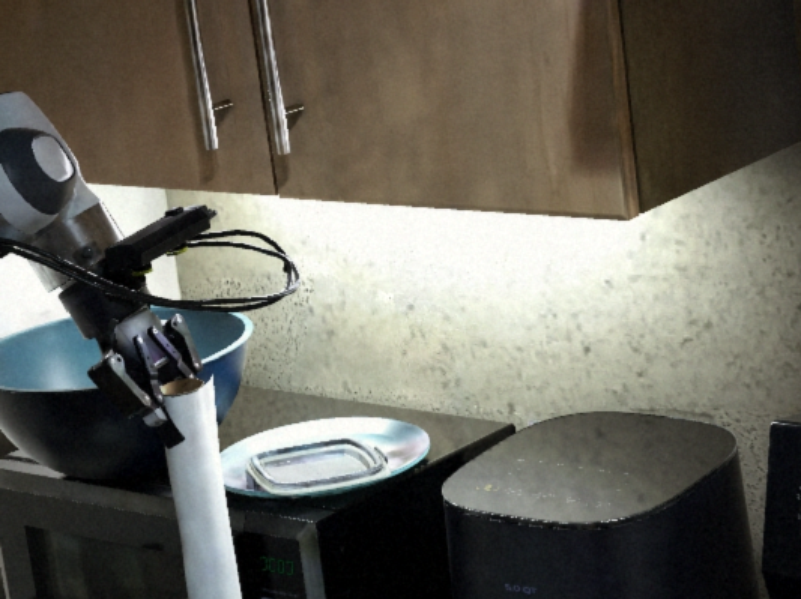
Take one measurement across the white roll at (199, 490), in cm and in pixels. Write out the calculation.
True size ≈ 4.8 cm
Opposite edges: (173, 494), (223, 487)
Apparent size = √((223 - 173)² + (494 - 487)²) = 50 px
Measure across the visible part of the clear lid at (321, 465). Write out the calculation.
True size ≈ 14.0 cm
Opposite edges: (246, 478), (386, 455)
Apparent size = √((386 - 246)² + (478 - 455)²) = 142 px
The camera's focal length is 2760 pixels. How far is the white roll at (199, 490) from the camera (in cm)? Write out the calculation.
Distance = focal length · true size / apparent size = 2760 · 4.8 / 50 = 265.0 cm
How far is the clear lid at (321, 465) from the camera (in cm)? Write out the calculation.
Distance = focal length · true size / apparent size = 2760 · 14.0 / 142 = 272.1 cm
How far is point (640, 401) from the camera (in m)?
2.808
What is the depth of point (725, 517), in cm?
261.7
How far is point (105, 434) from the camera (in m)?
2.736
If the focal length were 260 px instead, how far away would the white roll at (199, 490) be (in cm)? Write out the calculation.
Distance = focal length · true size / apparent size = 260 · 4.8 / 50 = 25.0 cm
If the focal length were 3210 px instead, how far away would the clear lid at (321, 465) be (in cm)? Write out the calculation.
Distance = focal length · true size / apparent size = 3210 · 14.0 / 142 = 316.5 cm
